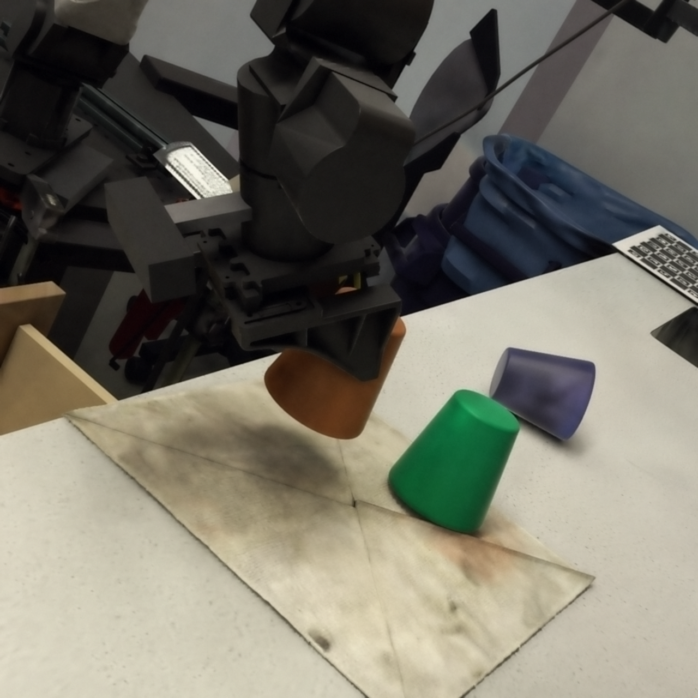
From where the camera is, is the spot at (365, 4) the more distant one compared to the purple-blue cup at (559, 397)?
No.
For the spot at (106, 214) and the green cup at (467, 428), whose distance to the camera is larger? Answer in a sentence.
When the spot at (106, 214) and the green cup at (467, 428) are compared by camera distance, the farther is the spot at (106, 214).
how far is the green cup at (467, 428) from the spot at (106, 214) in real life
Give it in millimetres. Answer in a sentence.
The spot at (106, 214) and the green cup at (467, 428) are 434 mm apart.
What's the depth of the spot at (359, 560) in this frame? Give it in millimetres. Answer in a sentence.
The photo places the spot at (359, 560) at a depth of 700 mm.
How far away does the spot at (349, 52) sit from the point where this was shot? Give it in millimetres. Answer in a sentence.
From the viewpoint of this photo, the spot at (349, 52) is 614 mm away.
Between the purple-blue cup at (559, 397) and the spot at (349, 52), what's the distance? Give it in millimetres. Answer in a sentence.
A straight line from the purple-blue cup at (559, 397) to the spot at (349, 52) would be 477 mm long.
Depth check: is the spot at (645, 320) in front of the spot at (690, 18) from the camera's point of view?
No.
How far is the spot at (690, 18) located from the spot at (645, 320)? Give it in millimetres. Answer in a sentence.
Taking depth into account, the spot at (690, 18) and the spot at (645, 320) are 435 mm apart.
